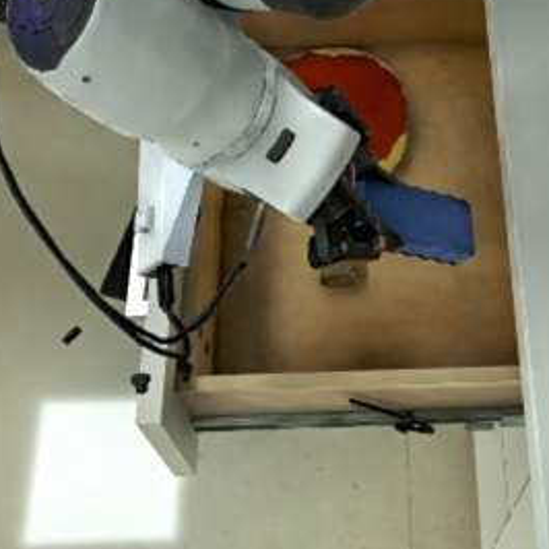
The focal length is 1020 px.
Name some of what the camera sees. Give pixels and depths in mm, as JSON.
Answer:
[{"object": "blue board eraser", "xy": [407, 207], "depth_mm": 795}]

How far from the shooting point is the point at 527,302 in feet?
2.334

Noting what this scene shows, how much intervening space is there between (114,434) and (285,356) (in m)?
0.778

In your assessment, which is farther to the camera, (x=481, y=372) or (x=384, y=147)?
(x=384, y=147)

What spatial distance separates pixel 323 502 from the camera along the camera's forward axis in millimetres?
1534

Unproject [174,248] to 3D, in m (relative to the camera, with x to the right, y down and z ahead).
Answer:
(-0.063, -0.018, 0.670)

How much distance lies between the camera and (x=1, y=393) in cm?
165.6

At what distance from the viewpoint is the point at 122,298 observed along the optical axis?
161.2cm

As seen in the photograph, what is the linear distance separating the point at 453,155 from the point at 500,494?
406 mm

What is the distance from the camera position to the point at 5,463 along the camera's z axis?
63.47 inches

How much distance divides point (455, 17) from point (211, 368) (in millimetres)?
403

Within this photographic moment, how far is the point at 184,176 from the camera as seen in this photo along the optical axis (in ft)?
2.234

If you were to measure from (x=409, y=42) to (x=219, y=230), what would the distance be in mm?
274

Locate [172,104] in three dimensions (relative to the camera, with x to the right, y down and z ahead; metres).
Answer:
(-0.055, -0.092, 0.556)

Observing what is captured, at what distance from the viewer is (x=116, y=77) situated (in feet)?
1.736

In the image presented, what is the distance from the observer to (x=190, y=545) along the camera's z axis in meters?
1.534

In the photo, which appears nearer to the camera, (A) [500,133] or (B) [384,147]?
(A) [500,133]
